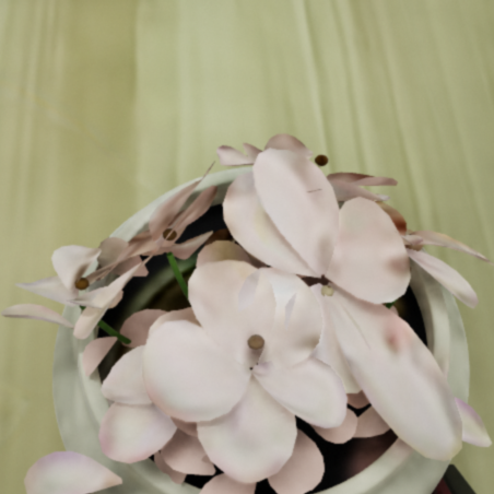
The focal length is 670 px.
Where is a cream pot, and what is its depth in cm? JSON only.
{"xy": [259, 350], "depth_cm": 11.7}
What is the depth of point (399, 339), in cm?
12.5
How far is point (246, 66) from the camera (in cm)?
30.5
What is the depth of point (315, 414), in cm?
10.8
